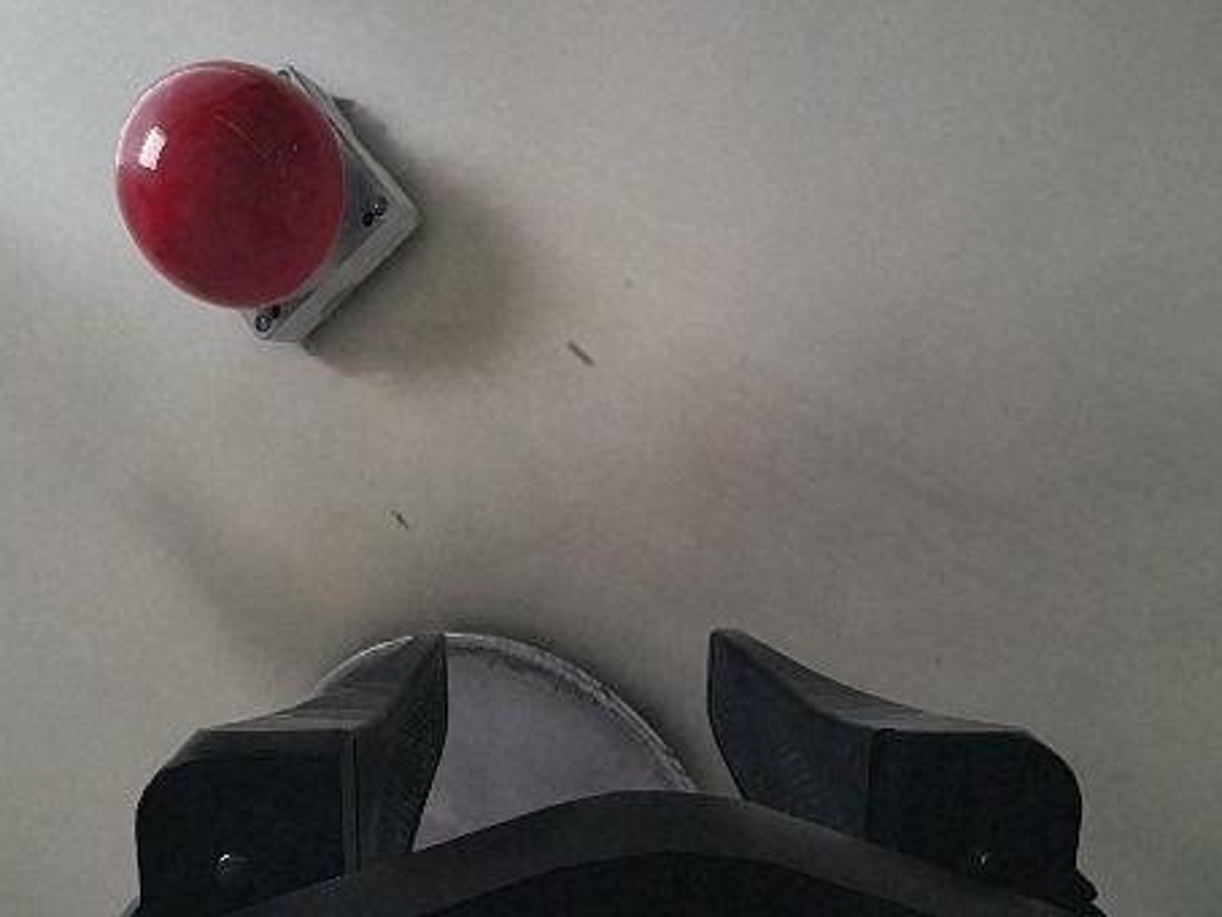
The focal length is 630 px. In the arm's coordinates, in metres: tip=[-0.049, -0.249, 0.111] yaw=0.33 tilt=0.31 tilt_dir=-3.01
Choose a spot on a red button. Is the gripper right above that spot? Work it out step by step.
Red button: pixel (287, 211)
Spot straight below the gripper: (639, 562)
Gap right in the picture ≈ -0.112 m
Gap up in the picture ≈ 0.128 m
Picture right, in the arm's axes = (cos(yaw), sin(yaw)) = (cos(0.33), sin(0.33)) = (0.946, 0.324)
Picture up, in the arm's axes = (-sin(yaw), cos(yaw)) = (-0.324, 0.946)
Move = gap right × picture right + gap up × picture up = -0.112 × (0.946, 0.324) + 0.128 × (-0.324, 0.946) = (-0.147, 0.085) m
Goal = tip + move = (-0.049, -0.249) + (-0.147, 0.085) = (-0.196, -0.164) m
Distance to move = √((-0.147)² + 0.085²) = 0.170 m
Lined up (within 0.02 m)? 0.170 ≥ 0.02, so no
